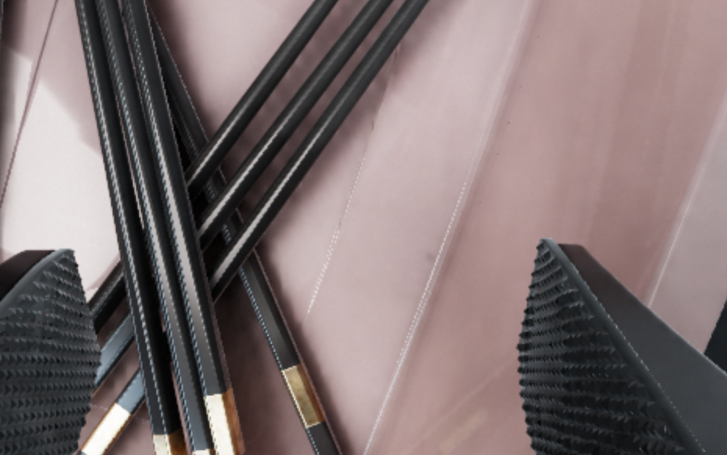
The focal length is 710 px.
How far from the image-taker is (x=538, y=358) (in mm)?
92

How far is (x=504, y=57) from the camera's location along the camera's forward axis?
0.672 feet

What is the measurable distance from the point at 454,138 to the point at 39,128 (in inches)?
4.78

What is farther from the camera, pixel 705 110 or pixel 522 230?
pixel 522 230

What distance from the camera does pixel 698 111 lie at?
129mm

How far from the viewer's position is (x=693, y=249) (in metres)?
0.127

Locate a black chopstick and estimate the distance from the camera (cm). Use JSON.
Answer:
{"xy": [288, 366], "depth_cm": 21.0}

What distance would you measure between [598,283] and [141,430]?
0.178 m

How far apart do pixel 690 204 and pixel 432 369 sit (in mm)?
96

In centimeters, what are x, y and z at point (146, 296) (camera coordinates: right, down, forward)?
(-6.0, 1.9, 19.4)

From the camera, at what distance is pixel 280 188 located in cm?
19.4

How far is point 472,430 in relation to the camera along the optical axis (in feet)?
0.561

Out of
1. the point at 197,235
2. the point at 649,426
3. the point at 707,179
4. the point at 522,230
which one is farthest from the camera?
the point at 197,235

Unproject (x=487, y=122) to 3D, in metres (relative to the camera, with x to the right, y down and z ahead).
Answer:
(0.036, -0.031, 0.207)

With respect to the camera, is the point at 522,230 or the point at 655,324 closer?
the point at 655,324

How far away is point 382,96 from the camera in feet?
0.676

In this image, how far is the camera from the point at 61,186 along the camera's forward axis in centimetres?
20.8

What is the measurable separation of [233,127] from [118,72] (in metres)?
0.033
